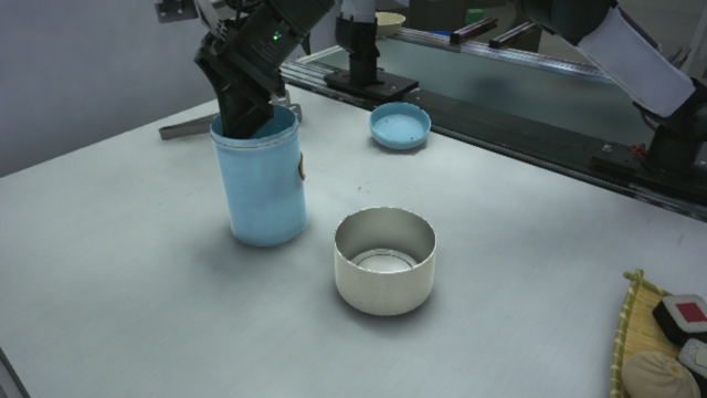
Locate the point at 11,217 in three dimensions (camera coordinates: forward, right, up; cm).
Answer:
(65.9, -50.1, -2.7)

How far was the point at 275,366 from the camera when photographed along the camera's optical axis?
445 mm

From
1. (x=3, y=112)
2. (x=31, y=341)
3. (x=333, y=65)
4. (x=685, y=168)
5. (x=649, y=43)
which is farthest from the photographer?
(x=333, y=65)

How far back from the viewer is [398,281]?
461mm

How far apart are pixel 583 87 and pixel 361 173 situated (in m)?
0.622

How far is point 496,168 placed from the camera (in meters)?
0.743

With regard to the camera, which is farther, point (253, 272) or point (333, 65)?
point (333, 65)

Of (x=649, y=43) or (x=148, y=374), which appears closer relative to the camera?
(x=148, y=374)

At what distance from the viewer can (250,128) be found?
0.522 metres

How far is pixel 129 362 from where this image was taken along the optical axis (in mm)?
452

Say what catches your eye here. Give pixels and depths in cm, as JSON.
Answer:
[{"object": "light blue round lid", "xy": [382, 123], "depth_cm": 84.5}, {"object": "beige round bowl", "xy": [400, 239], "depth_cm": 56.2}]

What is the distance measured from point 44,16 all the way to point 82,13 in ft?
0.203

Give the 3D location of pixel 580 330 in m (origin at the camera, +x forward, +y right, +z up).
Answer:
(0.474, 0.239, -0.138)

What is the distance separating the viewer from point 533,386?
1.384ft

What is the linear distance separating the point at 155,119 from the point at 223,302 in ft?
2.136

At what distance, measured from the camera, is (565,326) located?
0.477 meters

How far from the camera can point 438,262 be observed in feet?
1.844

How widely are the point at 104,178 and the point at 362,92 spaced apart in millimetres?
540
